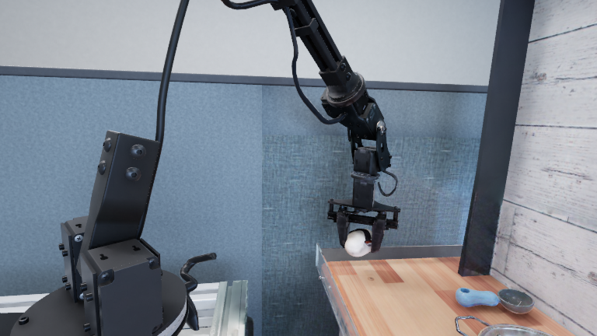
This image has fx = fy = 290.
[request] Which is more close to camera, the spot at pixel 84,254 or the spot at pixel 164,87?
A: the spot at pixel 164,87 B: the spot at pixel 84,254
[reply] B
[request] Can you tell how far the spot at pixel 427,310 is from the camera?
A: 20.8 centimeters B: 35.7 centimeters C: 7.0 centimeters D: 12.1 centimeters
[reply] B
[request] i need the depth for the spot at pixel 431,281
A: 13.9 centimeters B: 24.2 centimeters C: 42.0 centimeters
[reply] C
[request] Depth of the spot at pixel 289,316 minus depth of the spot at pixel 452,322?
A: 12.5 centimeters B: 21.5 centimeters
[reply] B
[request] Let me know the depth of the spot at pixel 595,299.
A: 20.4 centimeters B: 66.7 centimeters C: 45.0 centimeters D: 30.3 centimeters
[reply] D
